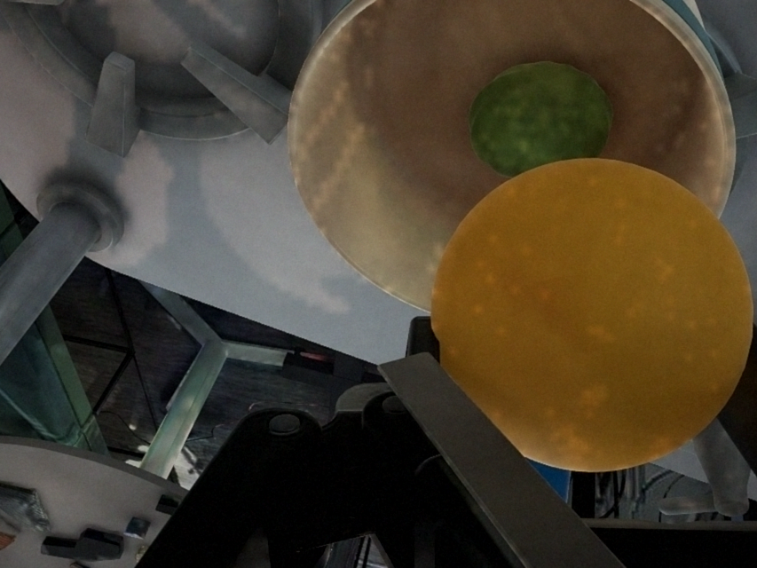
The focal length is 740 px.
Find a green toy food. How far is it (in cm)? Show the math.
Location: (558, 110)
Edges: (470, 132), (608, 99)
Apparent size = √((608 − 470)² + (132 − 99)²) = 142 px
Physical size ≈ 4.4 cm
Depth = focal length × physical size ÷ apparent size = 740 × 4.4 ÷ 142 = 22.9 cm
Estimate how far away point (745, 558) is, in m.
0.091
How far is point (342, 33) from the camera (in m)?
0.225
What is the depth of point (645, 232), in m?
0.130
